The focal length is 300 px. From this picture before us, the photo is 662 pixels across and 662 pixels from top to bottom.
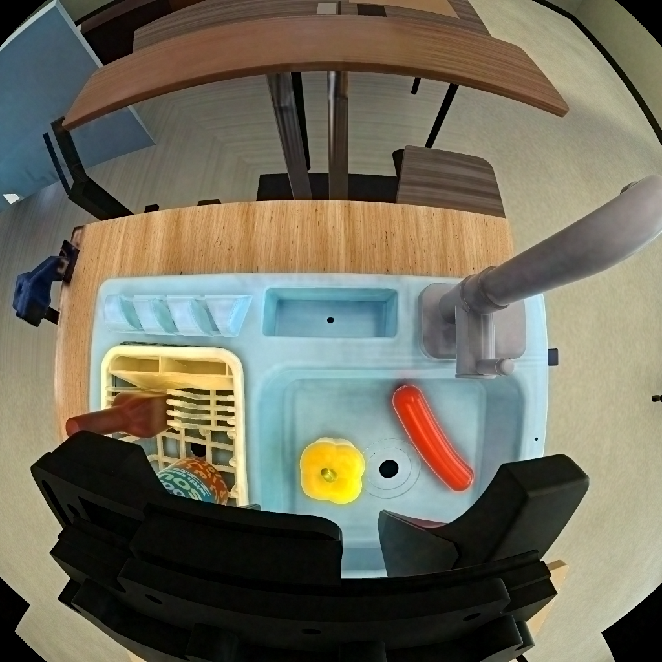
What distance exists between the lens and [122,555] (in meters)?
0.029

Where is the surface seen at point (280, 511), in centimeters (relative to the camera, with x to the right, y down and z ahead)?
(-4.5, 16.1, 23.2)

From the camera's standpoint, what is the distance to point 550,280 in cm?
9.3

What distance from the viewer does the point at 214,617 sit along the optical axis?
2.2 cm

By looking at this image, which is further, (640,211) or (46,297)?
(46,297)

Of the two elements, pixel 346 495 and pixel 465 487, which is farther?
pixel 465 487

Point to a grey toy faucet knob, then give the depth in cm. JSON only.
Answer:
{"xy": [490, 368], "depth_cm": 13.1}

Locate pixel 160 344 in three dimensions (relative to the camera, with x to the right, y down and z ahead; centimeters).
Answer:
(-13.3, 1.0, 20.8)

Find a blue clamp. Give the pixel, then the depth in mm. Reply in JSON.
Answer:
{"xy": [32, 296], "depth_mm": 230}

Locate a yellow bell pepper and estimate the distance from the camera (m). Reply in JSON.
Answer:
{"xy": [322, 461], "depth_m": 0.192}

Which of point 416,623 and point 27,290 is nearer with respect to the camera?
point 416,623

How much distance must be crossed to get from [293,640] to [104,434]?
189 mm

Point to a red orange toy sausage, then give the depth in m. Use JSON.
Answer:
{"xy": [429, 443], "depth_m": 0.224}

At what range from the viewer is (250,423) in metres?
0.199

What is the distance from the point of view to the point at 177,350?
7.72 inches

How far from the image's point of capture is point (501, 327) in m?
0.196

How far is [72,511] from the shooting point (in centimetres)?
3.5

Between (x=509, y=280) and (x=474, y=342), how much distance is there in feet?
0.156

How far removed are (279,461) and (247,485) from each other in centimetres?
4.8

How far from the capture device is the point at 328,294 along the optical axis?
22.8 cm

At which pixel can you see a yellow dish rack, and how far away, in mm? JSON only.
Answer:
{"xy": [149, 365], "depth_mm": 238}

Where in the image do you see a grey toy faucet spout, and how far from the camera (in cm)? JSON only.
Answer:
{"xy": [551, 259], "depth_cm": 8.7}

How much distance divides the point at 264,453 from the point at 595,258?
226 mm
